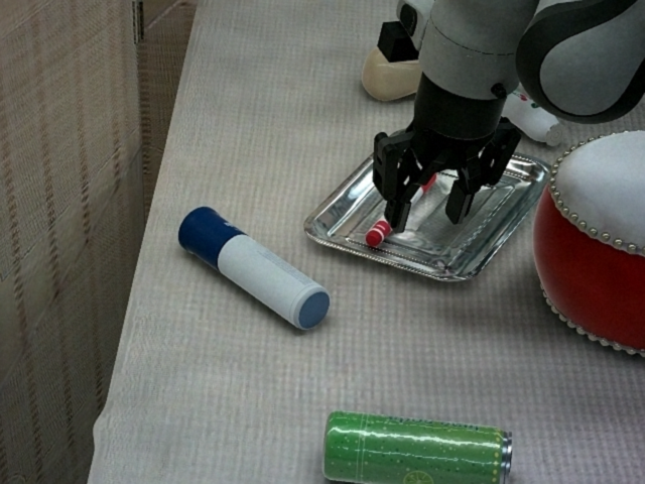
### Determine whether the white spray can seen at (253, 276) is located at a distance greater than 1 m from the camera. True or false?
true

### Determine whether the spot at pixel (353, 137) is located at a distance greater than 4 m from the camera. True or false?
false

### Determine whether the spot at pixel (219, 191) is located at a distance greater than 0.69 m from the camera. True or false?
true

### Determine whether the spot at pixel (198, 23) is located at a distance greater than 5 m from the camera. True or false?
false

